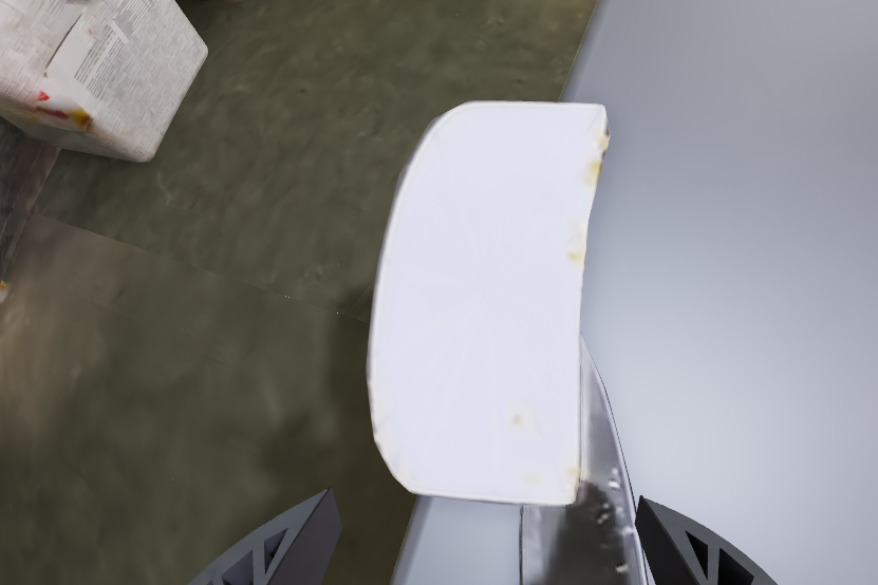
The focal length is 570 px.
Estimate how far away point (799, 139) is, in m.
0.204
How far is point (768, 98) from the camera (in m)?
0.205
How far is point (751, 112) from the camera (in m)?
0.204
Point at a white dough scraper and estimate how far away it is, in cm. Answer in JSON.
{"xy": [477, 256], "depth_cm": 19.0}
